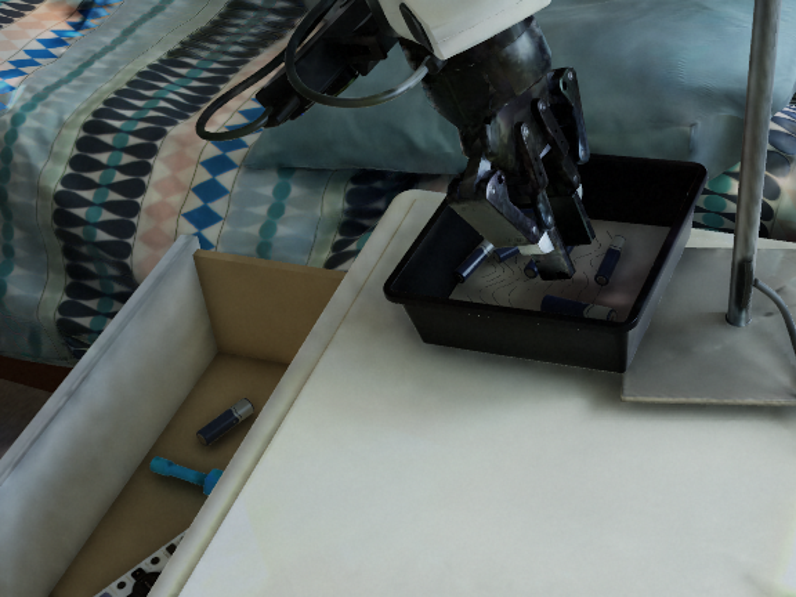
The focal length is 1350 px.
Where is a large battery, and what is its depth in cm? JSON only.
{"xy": [213, 429], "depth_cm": 105.7}
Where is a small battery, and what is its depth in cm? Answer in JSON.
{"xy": [478, 254], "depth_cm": 92.1}
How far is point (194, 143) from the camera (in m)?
1.23
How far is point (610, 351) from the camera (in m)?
0.82
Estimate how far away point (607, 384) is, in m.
0.84
